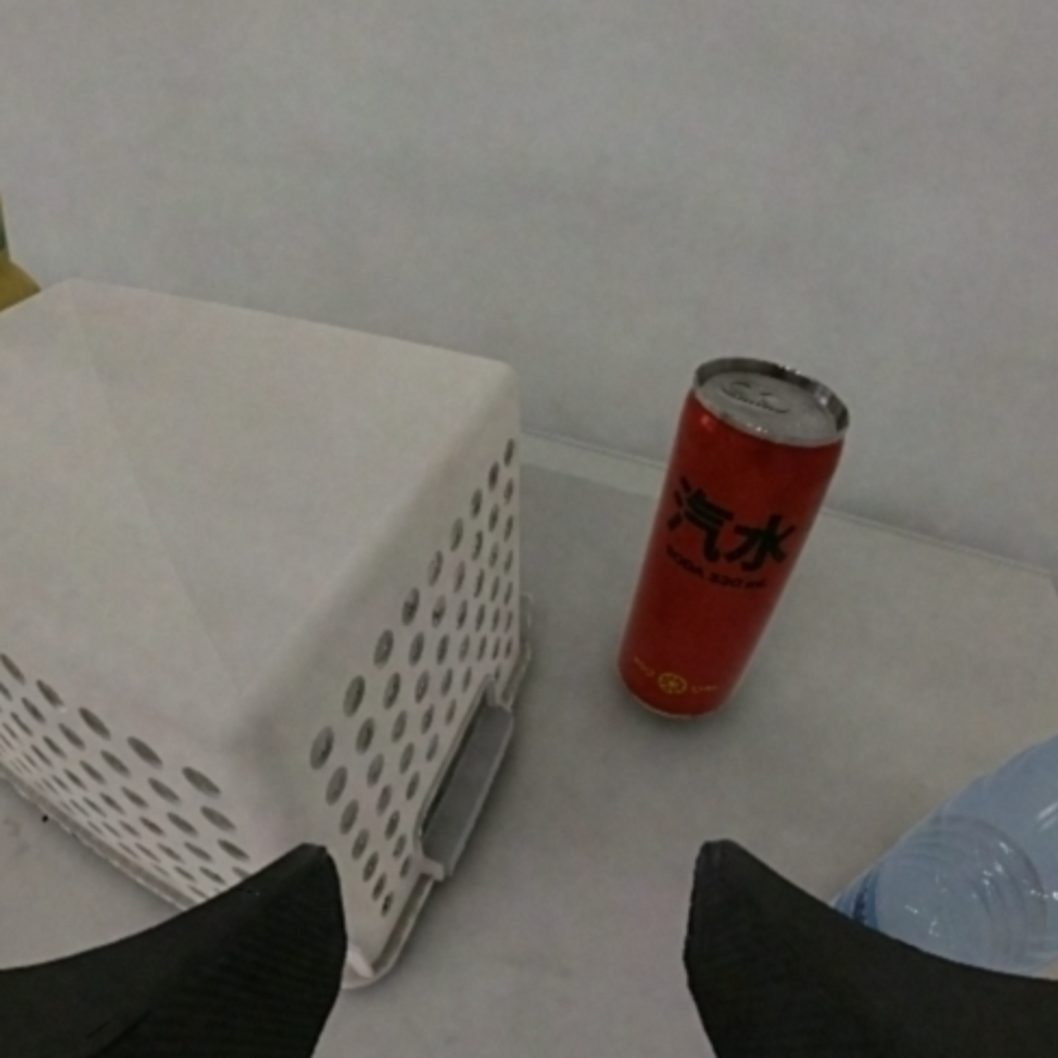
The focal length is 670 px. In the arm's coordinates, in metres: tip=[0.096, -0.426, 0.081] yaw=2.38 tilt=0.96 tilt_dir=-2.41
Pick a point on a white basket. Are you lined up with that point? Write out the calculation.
White basket: pixel (244, 578)
Where the gripper would land if lowered vertically: (481, 1031)
Gap right in the image ≈ -0.057 m
Gap up in the image ≈ 0.061 m
Image right, in the arm's axes = (cos(yaw), sin(yaw)) = (cos(2.38), sin(2.38)) = (-0.724, 0.690)
Image up, in the arm's axes = (-sin(yaw), cos(yaw)) = (-0.690, -0.724)
Move = gap right × image right + gap up × image up = -0.057 × (-0.724, 0.690) + 0.061 × (-0.690, -0.724) = (-0.001, -0.083) m
New position = tip + move = (0.096, -0.426) + (-0.001, -0.083) = (0.095, -0.509) m
Distance to move = √((-0.001)² + (-0.083)²) = 0.083 m
Lined up (within 0.02 m)? 0.083 ≥ 0.02, so no
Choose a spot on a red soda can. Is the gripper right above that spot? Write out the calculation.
Red soda can: pixel (754, 539)
Where the gripper would land if lowered vertically: (481, 1031)
Gap right in the image ≈ 0.077 m
Gap up in the image ≈ 0.130 m
Image right, in the arm's axes = (cos(yaw), sin(yaw)) = (cos(2.38), sin(2.38)) = (-0.724, 0.690)
Image up, in the arm's axes = (-sin(yaw), cos(yaw)) = (-0.690, -0.724)
Move = gap right × image right + gap up × image up = 0.077 × (-0.724, 0.690) + 0.130 × (-0.690, -0.724) = (-0.145, -0.041) m
New position = tip + move = (0.096, -0.426) + (-0.145, -0.041) = (-0.049, -0.467) m
Distance to move = √((-0.145)² + (-0.041)²) = 0.151 m
Lined up (within 0.02 m)? 0.151 ≥ 0.02, so no
